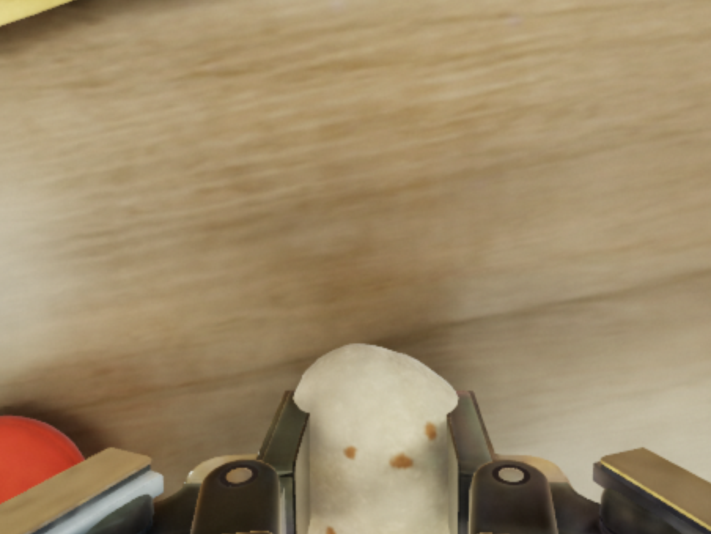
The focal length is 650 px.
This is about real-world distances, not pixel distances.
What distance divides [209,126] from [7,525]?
0.300ft

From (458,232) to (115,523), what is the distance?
96 millimetres

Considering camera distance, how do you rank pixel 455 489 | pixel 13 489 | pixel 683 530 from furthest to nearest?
pixel 13 489
pixel 455 489
pixel 683 530

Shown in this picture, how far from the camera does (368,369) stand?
130 millimetres

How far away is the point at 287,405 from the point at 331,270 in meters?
0.037

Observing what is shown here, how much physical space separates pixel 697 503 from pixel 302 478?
0.067 m

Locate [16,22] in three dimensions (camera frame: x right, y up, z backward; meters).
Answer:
(-0.072, 0.052, -0.143)

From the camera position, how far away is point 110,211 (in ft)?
0.511

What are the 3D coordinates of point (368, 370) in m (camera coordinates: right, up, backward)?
(0.003, -0.021, -0.130)

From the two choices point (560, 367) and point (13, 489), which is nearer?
point (13, 489)

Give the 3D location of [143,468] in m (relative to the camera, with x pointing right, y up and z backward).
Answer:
(-0.031, -0.030, -0.098)

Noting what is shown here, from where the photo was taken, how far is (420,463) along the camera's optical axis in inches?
4.92

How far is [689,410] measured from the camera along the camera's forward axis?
0.549 ft

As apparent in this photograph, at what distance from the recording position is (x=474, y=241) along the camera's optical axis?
0.155 meters

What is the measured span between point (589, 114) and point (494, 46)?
0.026 m

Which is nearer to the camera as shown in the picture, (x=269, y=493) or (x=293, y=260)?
(x=269, y=493)

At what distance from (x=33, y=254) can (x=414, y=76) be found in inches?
3.93

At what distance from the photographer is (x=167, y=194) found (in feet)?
0.505

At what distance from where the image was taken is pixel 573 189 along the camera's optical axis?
15.0 centimetres

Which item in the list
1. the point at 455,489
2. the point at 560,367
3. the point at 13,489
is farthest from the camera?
the point at 560,367

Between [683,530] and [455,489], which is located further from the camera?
[455,489]

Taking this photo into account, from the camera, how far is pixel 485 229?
0.153 meters

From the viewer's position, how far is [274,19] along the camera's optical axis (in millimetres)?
140
